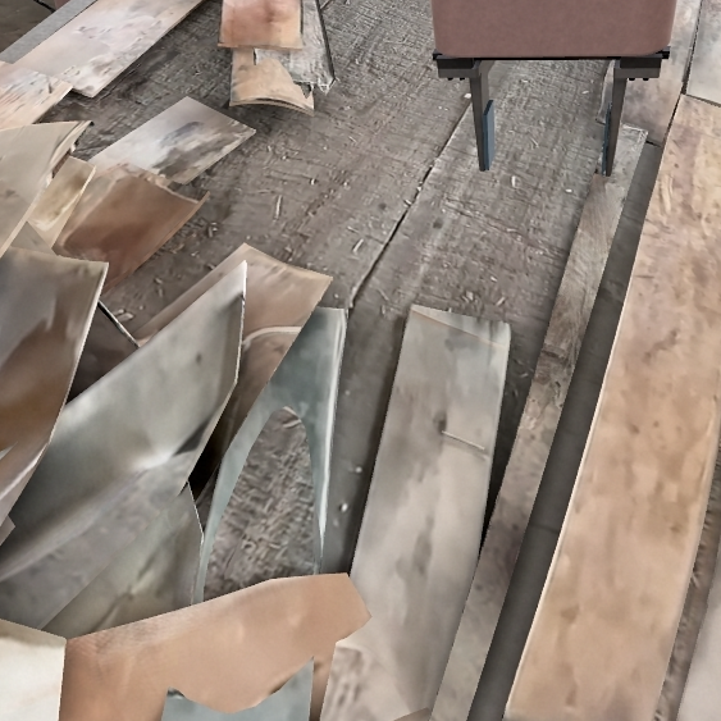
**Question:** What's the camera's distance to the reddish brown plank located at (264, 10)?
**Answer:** 774 millimetres

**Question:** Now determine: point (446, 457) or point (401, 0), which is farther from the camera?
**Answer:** Point (401, 0)

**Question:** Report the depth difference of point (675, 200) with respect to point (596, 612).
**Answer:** 273 millimetres

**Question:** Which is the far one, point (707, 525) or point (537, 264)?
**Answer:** Point (537, 264)

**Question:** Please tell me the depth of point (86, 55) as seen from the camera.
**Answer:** 724 millimetres

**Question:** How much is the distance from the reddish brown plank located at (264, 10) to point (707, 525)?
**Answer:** 615 millimetres

